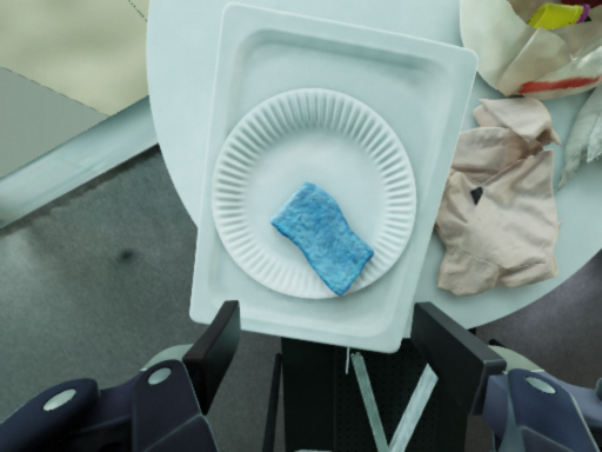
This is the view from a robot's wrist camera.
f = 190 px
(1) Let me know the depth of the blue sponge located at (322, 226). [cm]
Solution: About 20.6 centimeters from the camera.
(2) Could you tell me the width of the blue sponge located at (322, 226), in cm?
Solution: Just about 5.9 centimeters.
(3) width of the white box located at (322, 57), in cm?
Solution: 26.7 centimeters, roughly.
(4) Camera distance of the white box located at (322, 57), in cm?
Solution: About 20.1 centimeters.
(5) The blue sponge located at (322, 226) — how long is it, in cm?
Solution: About 11.1 centimeters.
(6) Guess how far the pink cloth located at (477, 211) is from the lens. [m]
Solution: It's 0.356 meters away.
